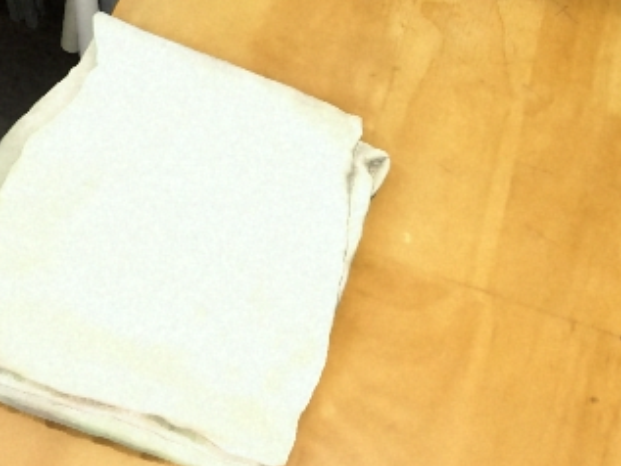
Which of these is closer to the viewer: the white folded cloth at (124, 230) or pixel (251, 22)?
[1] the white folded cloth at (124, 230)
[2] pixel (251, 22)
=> [1]
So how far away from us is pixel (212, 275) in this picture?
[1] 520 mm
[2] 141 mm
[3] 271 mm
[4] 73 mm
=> [1]
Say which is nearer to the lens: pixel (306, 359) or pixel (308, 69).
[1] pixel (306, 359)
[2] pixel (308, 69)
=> [1]
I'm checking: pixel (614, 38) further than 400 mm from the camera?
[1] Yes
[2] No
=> [1]
